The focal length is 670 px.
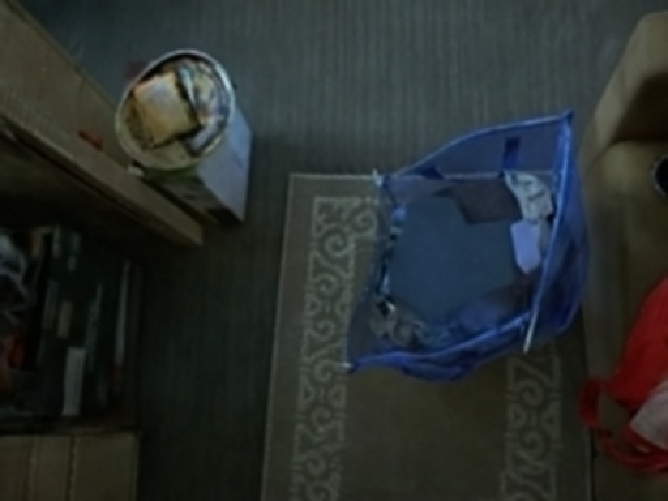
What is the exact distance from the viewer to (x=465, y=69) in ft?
5.76

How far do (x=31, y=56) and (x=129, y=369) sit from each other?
0.79 metres

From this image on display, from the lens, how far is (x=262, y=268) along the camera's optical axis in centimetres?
173.2

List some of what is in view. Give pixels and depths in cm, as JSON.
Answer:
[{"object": "blue open-top container", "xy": [458, 159], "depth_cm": 114.5}, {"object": "tan card", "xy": [171, 107], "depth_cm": 140.6}, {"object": "blue-grey flat sheet", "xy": [432, 239], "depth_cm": 118.3}]

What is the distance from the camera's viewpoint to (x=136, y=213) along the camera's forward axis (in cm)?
143.0

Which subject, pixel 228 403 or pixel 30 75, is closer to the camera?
pixel 30 75

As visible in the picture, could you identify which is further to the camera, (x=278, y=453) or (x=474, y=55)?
(x=474, y=55)

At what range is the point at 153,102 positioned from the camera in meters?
1.41

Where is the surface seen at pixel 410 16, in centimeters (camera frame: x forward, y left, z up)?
(182.1, -20.8, 63.9)

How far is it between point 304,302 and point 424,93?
2.079 ft

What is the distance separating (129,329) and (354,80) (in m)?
0.88

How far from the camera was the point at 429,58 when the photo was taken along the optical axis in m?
1.78

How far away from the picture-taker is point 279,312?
5.544ft

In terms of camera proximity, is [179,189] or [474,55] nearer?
[179,189]

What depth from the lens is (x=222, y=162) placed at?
5.111ft

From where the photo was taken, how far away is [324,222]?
1723mm

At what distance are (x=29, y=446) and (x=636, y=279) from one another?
1.10 m

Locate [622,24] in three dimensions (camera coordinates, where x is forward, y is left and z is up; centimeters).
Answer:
(170.6, -73.9, 57.9)
